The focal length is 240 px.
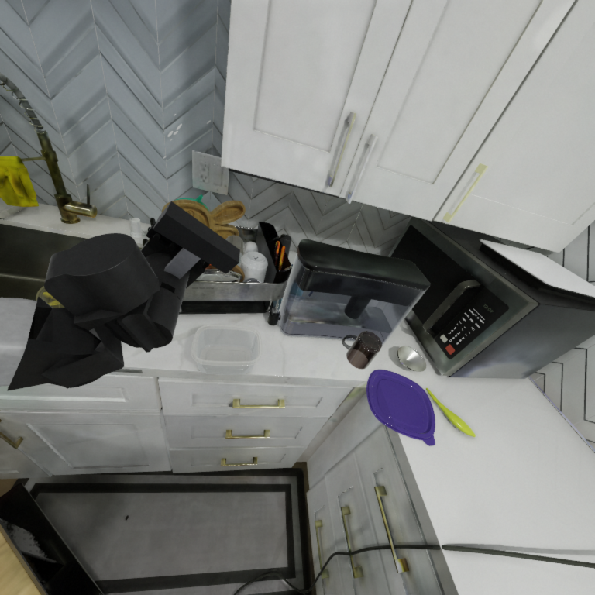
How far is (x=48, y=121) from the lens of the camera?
2.408ft

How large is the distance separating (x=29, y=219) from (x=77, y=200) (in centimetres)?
15.4

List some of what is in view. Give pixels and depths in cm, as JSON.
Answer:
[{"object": "dispenser cover", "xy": [351, 266], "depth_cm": 60.1}, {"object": "drawer", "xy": [197, 458], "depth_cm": 97.3}, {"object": "cabinet door", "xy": [443, 53], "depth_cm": 47.5}, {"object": "white rectangular slab", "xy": [521, 259], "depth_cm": 71.6}]

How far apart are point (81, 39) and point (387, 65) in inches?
30.82

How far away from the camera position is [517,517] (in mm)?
518

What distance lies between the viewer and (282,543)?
107.0 centimetres

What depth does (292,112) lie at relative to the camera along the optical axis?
20.25 inches

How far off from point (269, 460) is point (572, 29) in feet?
5.018

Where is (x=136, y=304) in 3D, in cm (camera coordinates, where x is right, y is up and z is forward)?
(-14.9, -0.6, 22.6)

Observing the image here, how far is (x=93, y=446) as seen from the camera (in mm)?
819

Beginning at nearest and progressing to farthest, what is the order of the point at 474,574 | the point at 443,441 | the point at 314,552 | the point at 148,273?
the point at 148,273 → the point at 474,574 → the point at 443,441 → the point at 314,552

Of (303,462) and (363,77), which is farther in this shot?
(303,462)

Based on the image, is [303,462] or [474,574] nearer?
[474,574]

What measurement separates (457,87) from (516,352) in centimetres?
70.2

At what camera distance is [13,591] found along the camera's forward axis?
40.2 cm

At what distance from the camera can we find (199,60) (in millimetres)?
680

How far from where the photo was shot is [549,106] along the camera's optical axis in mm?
553

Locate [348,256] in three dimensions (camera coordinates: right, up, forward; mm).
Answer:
(133, 109, 641)
